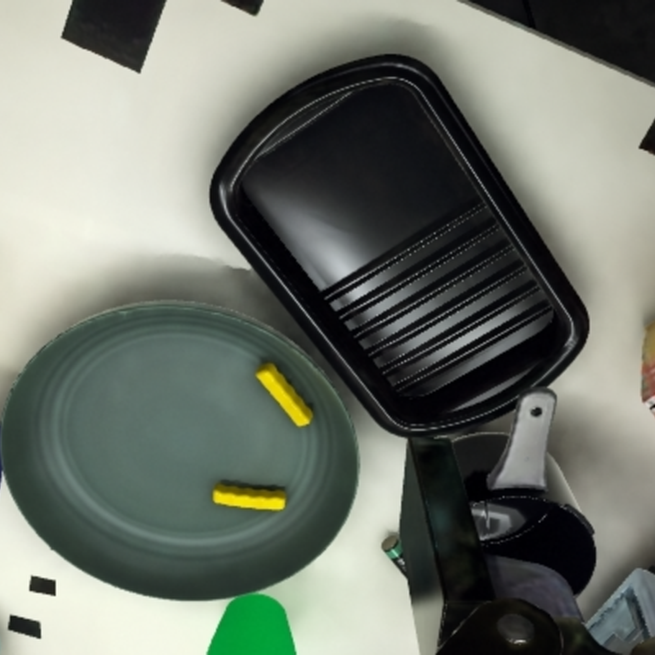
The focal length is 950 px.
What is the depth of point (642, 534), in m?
0.708
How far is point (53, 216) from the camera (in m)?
0.614
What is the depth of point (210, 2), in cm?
54.5
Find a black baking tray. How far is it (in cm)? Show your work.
Location: (352, 246)
Edges: (295, 320), (504, 181)
Span in pixels = √((504 - 295)² + (320 - 181)²) = 251 px
True span ≈ 15.3 cm
Distance from the camera = focal length · true span / span in pixels = 950 · 15.3 / 251 = 57.9 cm
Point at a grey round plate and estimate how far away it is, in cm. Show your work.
Location: (131, 451)
Edges: (0, 451), (358, 451)
Span in pixels = 358 - 0 = 358 px
True span ≈ 25.1 cm
Distance from the camera = focal length · true span / span in pixels = 950 · 25.1 / 358 = 66.6 cm
